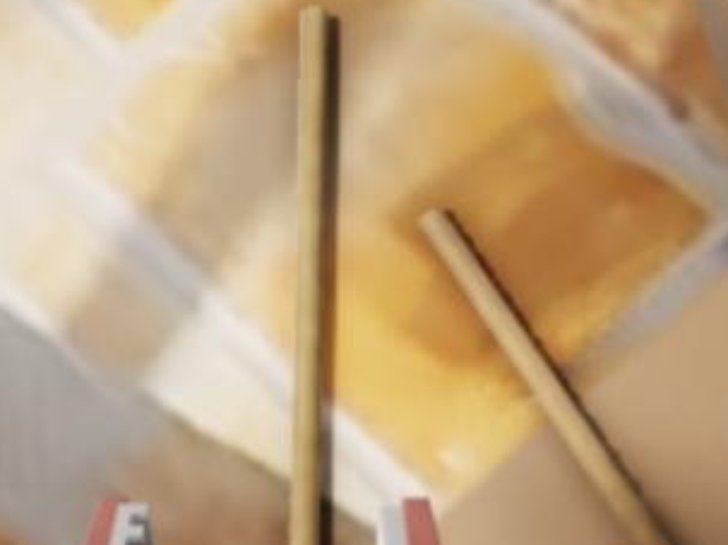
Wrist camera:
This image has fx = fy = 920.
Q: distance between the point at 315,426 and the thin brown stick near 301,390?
0.9 centimeters
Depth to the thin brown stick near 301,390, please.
22.2 centimeters
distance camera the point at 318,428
22.2 centimeters
